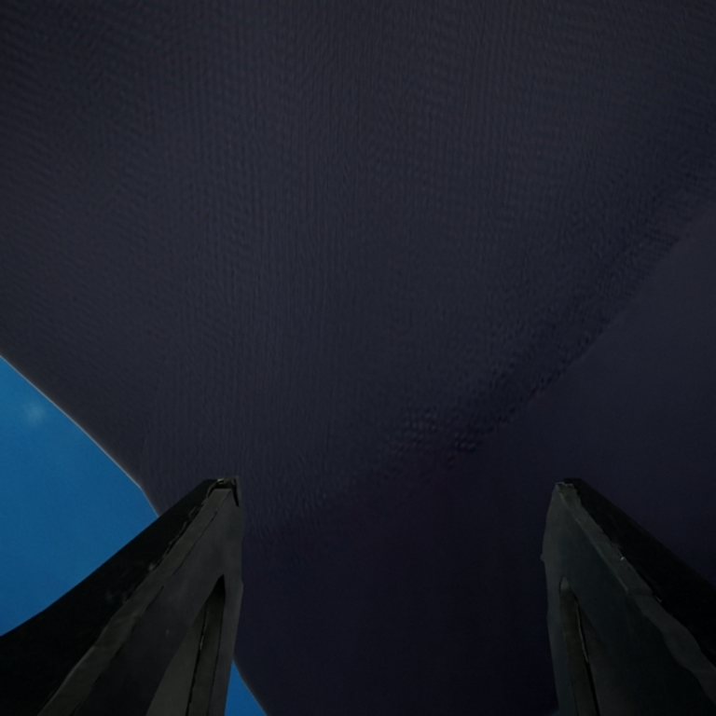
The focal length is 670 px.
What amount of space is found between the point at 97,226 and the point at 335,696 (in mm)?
168

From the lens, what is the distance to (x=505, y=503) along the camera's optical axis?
0.210 meters

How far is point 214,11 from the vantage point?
18.4 centimetres

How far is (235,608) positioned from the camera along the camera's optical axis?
0.319 feet

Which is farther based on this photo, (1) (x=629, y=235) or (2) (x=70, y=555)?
(2) (x=70, y=555)

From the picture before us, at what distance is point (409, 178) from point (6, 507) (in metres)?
0.874

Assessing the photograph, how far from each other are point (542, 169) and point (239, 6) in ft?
0.317

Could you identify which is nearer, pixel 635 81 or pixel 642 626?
pixel 642 626

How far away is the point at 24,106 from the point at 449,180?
0.411 feet

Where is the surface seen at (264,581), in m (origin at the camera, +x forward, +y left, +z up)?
(0.215, 0.030, -0.072)

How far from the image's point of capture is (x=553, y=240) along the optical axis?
0.657ft

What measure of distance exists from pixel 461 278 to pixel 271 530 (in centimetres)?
9.7

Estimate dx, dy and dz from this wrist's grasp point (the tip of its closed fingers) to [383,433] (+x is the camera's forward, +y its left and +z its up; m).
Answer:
(0.101, -0.003, 0.000)

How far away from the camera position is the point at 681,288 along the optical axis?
209 mm

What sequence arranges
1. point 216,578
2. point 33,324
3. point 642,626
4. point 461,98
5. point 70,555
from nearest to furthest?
point 642,626
point 216,578
point 461,98
point 33,324
point 70,555

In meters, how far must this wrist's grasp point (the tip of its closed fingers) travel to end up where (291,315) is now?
0.104

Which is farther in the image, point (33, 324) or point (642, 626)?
point (33, 324)

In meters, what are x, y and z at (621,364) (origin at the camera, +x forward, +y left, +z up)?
(0.209, -0.082, -0.002)

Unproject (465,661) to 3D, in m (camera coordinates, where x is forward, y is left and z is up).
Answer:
(0.217, -0.035, -0.099)

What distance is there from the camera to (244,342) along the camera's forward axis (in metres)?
0.198

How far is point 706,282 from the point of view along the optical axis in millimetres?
209

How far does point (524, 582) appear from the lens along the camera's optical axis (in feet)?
0.700

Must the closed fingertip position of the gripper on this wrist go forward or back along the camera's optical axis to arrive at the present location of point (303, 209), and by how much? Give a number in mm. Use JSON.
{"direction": "forward", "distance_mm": 90}

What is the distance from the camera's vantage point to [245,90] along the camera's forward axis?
186 mm

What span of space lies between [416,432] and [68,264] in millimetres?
118

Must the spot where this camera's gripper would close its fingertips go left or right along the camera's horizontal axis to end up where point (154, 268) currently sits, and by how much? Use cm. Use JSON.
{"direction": "left", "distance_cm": 6.5}

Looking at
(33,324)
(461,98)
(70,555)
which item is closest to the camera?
(461,98)
